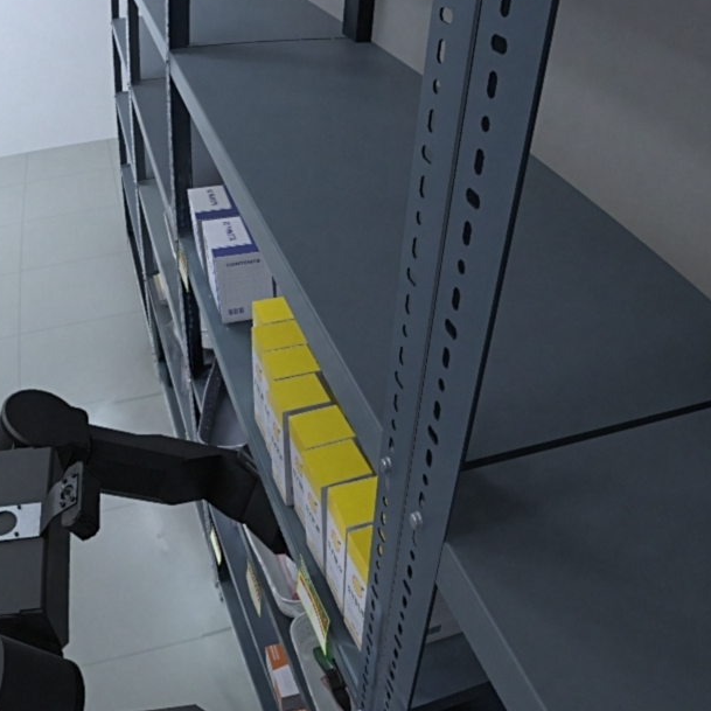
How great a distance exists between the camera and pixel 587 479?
1.666 feet

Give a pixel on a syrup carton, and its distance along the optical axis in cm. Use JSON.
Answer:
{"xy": [319, 473], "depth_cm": 81.1}

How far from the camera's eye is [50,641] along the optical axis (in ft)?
2.56

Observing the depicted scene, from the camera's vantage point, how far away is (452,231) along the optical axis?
381mm

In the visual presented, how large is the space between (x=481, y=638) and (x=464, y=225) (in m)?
0.24

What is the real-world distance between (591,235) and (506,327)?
23.4cm

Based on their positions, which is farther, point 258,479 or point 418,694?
point 258,479

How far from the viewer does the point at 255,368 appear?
1.05 metres

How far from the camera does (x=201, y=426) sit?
1.55 m

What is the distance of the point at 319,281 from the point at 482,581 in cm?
34.5

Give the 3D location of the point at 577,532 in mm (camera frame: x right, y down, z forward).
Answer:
(143, 114, 468)

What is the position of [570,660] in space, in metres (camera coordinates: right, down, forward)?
(0.119, 0.170, 0.391)

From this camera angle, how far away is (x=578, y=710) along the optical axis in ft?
1.20

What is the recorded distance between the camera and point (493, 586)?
0.43 m

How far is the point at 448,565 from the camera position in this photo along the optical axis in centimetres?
45.8

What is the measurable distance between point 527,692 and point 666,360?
14.10 inches
